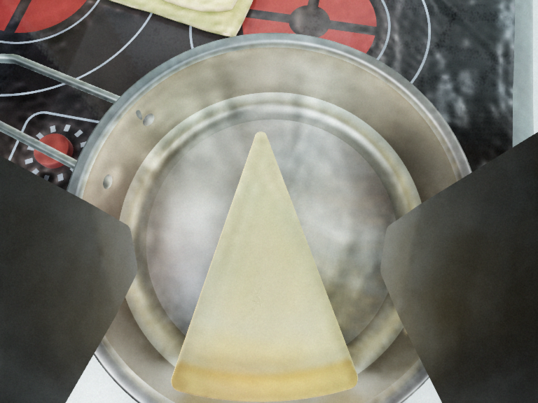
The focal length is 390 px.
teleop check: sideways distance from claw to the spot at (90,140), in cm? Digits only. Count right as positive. -4.2
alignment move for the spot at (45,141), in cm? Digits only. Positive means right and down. [-7.3, -0.5]
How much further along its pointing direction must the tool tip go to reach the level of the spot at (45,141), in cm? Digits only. 5.6
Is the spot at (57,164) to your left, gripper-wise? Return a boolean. true
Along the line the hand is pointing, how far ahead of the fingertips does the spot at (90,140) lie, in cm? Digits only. 2.2
